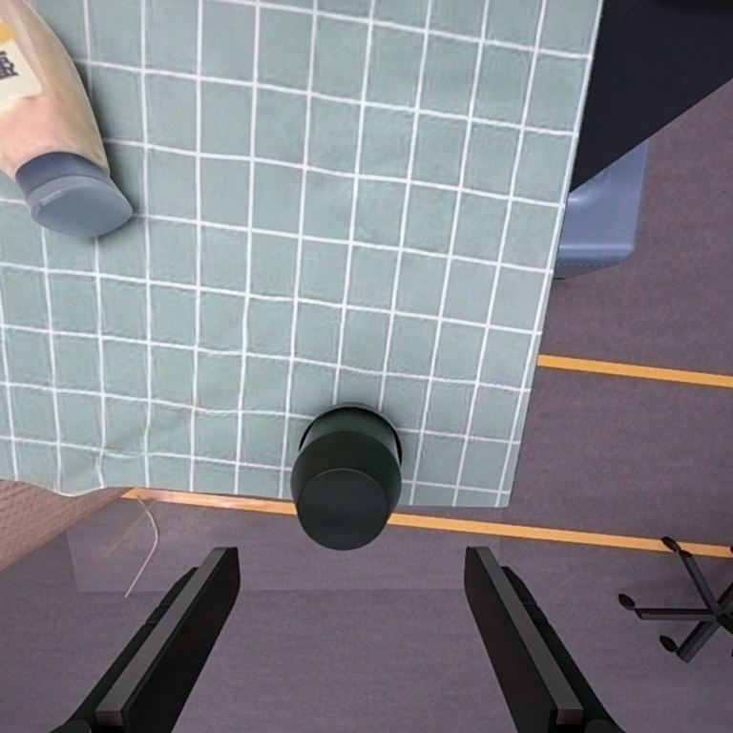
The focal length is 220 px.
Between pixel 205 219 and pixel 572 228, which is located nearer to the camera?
pixel 205 219

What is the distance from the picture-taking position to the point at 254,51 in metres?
0.15

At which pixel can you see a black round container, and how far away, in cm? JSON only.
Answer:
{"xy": [367, 476], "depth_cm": 11.6}

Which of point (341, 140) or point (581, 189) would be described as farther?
point (581, 189)

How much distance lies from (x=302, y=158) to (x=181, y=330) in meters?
0.16

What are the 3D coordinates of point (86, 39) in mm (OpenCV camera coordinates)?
(-193, -226, 151)

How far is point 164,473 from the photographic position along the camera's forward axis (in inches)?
7.57

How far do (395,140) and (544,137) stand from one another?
11.0 cm

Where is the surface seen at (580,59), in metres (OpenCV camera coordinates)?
(0.152, -0.217, 0.154)

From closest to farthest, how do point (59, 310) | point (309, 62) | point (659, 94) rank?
point (309, 62) → point (59, 310) → point (659, 94)

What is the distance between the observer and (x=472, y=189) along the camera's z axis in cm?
16.5

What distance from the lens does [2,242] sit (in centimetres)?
16.7

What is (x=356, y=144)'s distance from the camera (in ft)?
0.53

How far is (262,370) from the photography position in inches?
7.13

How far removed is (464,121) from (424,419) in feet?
0.74

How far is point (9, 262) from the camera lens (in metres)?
0.17

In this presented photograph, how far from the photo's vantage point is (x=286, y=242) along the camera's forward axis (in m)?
0.17

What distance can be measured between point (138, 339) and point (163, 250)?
0.07 meters
